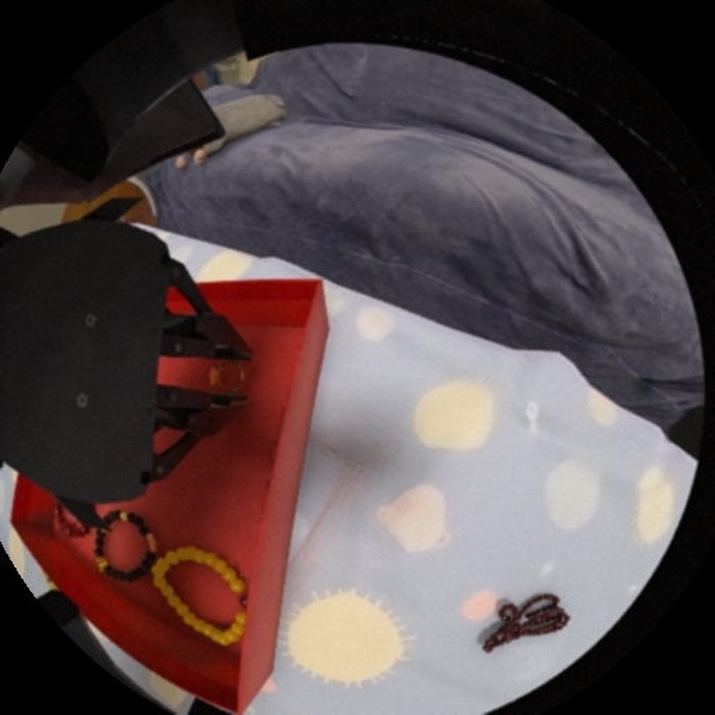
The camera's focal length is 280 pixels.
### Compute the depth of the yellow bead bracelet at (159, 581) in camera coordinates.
9.3 centimeters.

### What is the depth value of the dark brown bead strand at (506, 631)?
7.7 centimeters.

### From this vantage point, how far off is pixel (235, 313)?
19.6 centimeters.

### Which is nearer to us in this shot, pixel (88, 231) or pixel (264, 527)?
Pixel (88, 231).

